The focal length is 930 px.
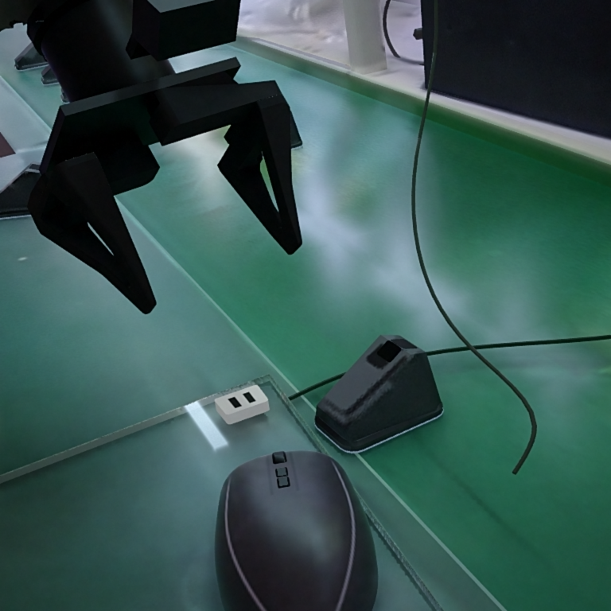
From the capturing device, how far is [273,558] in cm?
39.0

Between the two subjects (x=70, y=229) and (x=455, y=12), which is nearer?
(x=70, y=229)

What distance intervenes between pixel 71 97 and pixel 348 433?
23.3cm

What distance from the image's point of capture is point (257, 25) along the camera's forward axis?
1469 millimetres

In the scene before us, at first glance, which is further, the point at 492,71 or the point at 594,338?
the point at 492,71

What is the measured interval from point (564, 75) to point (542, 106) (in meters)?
0.04

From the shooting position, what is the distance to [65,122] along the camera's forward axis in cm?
44.3

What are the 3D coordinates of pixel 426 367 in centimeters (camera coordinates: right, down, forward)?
(6.9, 3.6, 52.8)

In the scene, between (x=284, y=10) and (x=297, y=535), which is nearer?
(x=297, y=535)

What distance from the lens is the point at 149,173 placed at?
50.1cm

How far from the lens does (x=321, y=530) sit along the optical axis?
1.309ft

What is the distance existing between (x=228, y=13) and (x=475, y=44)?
626mm

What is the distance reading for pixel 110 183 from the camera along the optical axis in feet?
1.59

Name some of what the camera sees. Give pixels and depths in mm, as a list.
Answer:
- charging dock (363,395): 520 mm
- dark cable (509,383): 442 mm

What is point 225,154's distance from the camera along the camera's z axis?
529 mm

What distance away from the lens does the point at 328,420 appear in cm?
52.9

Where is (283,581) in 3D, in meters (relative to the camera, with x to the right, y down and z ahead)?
(-0.009, 0.115, 0.384)

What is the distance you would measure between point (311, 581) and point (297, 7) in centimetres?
120.6
